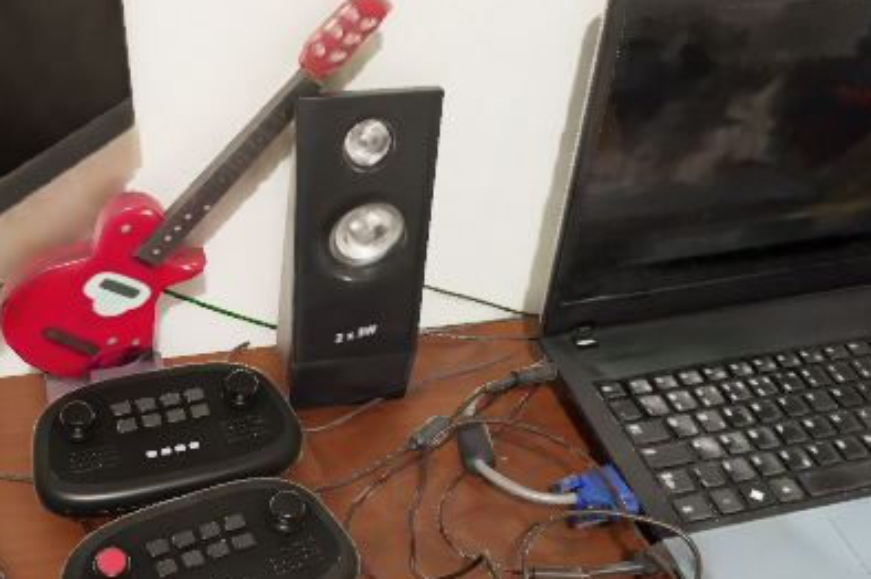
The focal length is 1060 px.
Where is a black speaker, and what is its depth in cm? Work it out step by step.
Pixel: (345, 323)
Endpoints: (282, 241), (426, 253)
Span in the image = √((426 − 282)² + (253 − 241)²) = 144 px
Actual span ≈ 8.7 cm
Depth = focal length × actual span / span in the image = 1060 × 8.7 / 144 = 64.0 cm
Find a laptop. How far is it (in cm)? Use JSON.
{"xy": [801, 244], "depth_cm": 69.0}
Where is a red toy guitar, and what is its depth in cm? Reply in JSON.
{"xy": [96, 319], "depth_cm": 61.5}
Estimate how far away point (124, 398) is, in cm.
60.4
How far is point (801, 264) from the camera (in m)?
0.701
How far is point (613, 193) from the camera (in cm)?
62.2
